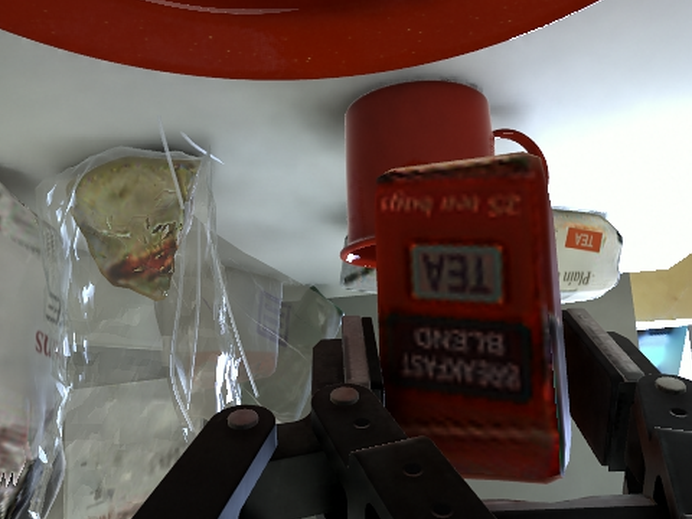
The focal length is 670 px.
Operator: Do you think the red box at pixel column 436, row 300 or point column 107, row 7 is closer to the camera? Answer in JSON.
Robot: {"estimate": "red box at pixel column 436, row 300"}
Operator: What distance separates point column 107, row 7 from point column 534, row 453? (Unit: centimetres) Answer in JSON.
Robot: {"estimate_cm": 18.9}
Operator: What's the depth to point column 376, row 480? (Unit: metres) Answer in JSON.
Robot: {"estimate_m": 0.093}
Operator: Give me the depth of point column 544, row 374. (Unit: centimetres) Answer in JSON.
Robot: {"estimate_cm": 13.2}
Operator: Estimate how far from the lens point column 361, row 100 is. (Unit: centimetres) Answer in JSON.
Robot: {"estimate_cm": 34.0}
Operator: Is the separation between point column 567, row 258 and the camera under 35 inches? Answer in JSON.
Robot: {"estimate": true}
